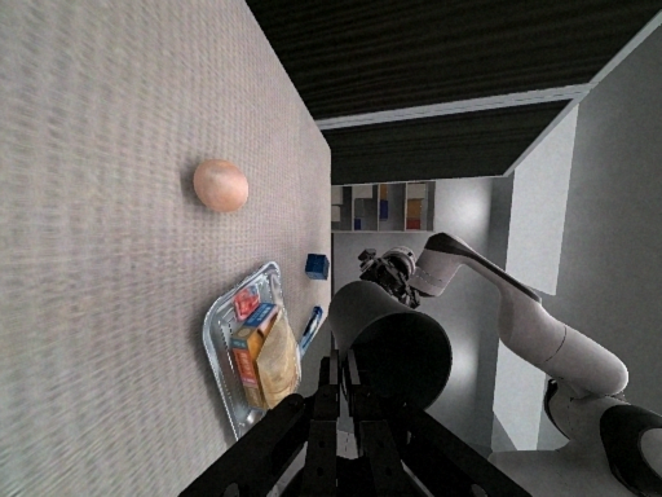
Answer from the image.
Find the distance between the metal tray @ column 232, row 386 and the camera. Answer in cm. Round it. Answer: 29
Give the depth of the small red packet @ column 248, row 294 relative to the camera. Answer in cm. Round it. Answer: 31
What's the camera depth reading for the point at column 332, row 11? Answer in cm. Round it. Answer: 61
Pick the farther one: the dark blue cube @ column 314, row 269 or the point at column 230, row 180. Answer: dark blue cube @ column 314, row 269
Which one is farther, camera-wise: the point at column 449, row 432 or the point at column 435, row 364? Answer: point at column 435, row 364
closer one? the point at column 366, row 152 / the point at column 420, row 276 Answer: point at column 420, row 276
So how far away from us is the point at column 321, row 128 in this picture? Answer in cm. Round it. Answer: 105
